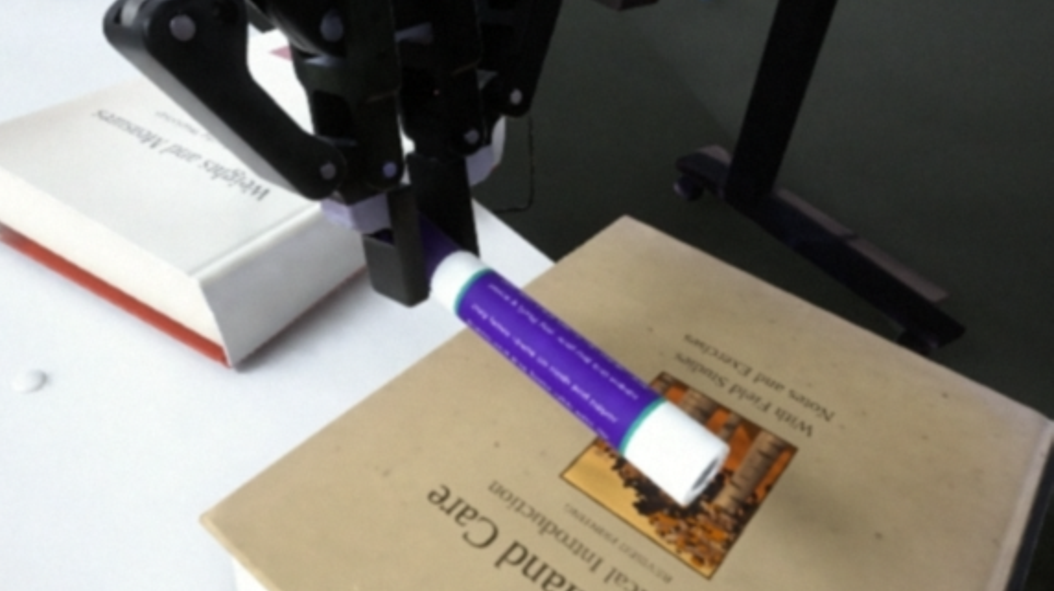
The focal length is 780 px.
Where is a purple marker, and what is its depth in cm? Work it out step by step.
Position in the image: (533, 350)
Edges: (435, 272), (711, 479)
Size in the image = √((711 − 435)² + (479 − 272)²) = 345 px
Physical size ≈ 9.2 cm
Distance = focal length × physical size / size in the image = 780 × 9.2 / 345 = 20.8 cm
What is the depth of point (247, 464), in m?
0.32
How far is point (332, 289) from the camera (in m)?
0.40
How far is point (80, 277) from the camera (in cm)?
39.3
